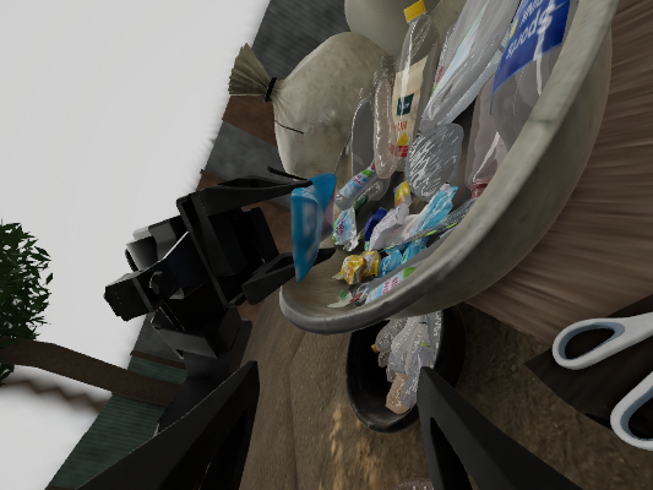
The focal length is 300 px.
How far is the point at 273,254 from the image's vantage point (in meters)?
0.293

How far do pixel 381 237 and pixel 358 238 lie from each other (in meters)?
0.124

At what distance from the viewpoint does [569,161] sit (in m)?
0.194

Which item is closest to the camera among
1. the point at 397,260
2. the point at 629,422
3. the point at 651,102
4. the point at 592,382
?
the point at 629,422

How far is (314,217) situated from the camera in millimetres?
186

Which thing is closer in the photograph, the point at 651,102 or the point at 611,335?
the point at 611,335

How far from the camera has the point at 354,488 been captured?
3.734ft

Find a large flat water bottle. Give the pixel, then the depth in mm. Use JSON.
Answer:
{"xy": [479, 27], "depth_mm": 354}

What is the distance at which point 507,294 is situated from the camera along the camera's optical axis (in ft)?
0.935

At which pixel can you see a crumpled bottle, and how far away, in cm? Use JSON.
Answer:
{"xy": [429, 152], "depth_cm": 44.5}

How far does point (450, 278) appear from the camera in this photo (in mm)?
220

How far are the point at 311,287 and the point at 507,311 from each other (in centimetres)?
28.7

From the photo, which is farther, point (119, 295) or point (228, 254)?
point (228, 254)

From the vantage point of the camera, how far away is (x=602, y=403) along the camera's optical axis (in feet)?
0.567

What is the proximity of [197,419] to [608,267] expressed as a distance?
0.280m

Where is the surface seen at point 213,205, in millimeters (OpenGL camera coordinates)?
(-85, 30, -223)

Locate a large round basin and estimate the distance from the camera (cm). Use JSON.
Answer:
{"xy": [556, 146], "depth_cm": 18.1}

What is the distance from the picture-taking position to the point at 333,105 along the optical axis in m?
0.681

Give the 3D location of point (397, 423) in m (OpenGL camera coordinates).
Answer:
(0.194, -0.488, -0.814)

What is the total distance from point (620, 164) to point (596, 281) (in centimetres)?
9.9
